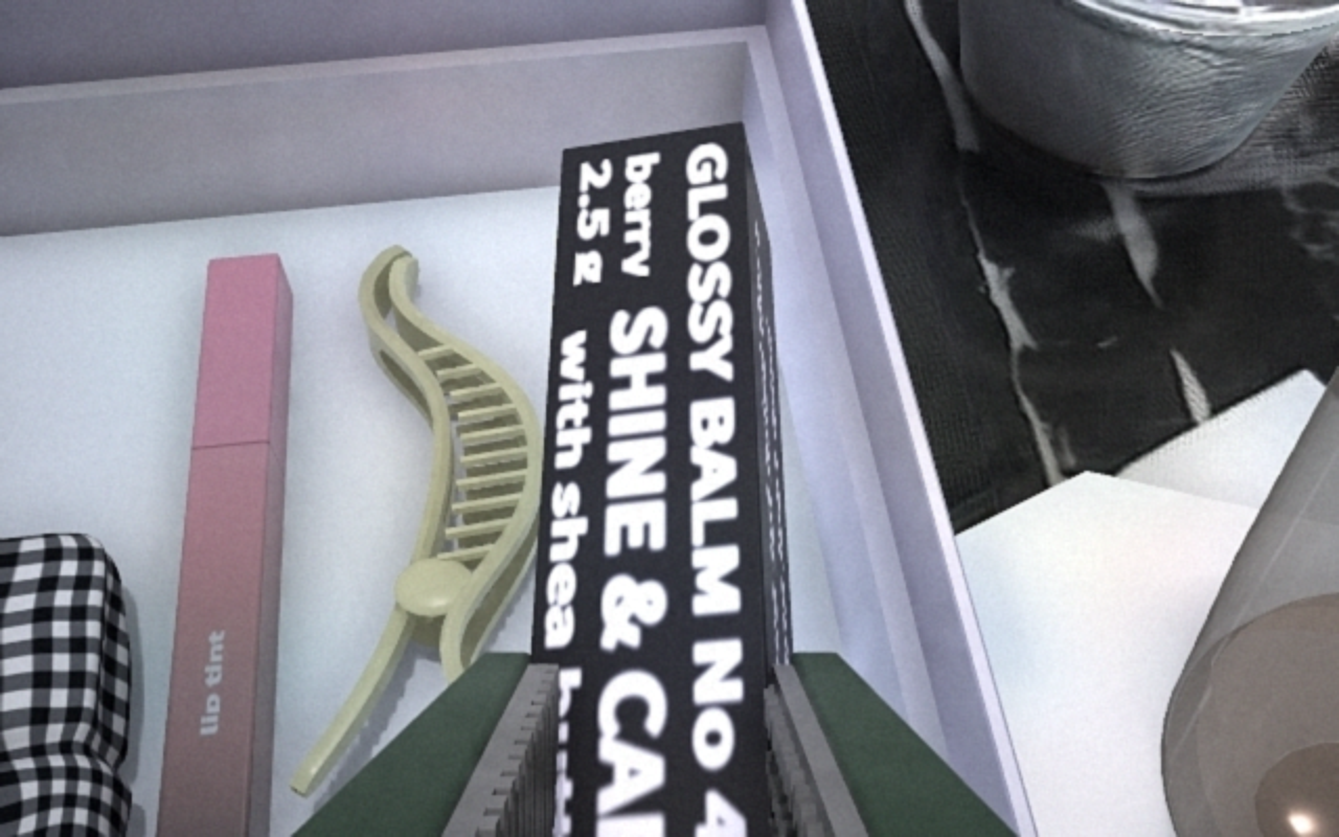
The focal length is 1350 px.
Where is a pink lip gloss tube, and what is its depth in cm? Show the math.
Pixel: (254, 335)
Endpoints: (182, 542), (282, 549)
Size in the image = sqrt((282 - 182)^2 + (549 - 542)^2) = 100 px
Actual size ≈ 1.7 cm
Depth = focal length * actual size / size in the image = 1350 * 1.7 / 100 = 22.9 cm
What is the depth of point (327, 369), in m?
0.254
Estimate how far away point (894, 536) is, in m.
0.195
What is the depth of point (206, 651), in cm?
20.8
